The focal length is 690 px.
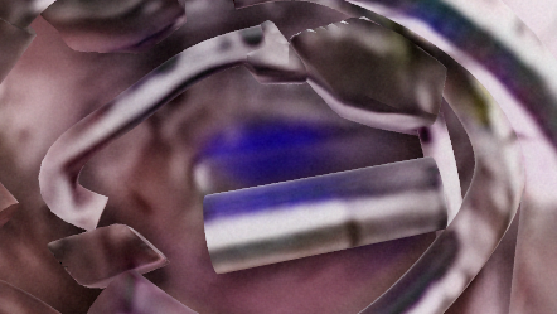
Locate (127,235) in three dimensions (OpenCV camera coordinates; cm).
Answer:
(-4.7, 2.4, 22.1)

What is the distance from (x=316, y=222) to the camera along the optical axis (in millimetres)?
211

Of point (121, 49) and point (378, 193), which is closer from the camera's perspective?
point (378, 193)

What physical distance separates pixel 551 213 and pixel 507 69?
0.151 ft

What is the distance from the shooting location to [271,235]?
0.693ft

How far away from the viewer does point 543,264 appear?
0.205 m

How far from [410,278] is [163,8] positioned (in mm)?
120

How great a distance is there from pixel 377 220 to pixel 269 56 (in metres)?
0.064

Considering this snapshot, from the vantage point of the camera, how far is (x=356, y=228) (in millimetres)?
211

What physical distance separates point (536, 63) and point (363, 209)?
0.069 meters

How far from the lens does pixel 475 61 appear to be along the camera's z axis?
0.211 m

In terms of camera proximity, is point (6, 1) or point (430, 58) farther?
point (430, 58)

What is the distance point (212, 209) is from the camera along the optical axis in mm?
215

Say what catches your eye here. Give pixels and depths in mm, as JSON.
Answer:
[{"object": "metal cylinder", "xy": [421, 198], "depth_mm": 209}]

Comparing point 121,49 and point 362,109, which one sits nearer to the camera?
point 362,109

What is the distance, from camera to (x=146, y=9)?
22.8 centimetres

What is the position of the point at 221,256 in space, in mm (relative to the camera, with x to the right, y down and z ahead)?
(-17, 30, 213)

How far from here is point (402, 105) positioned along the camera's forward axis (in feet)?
0.708
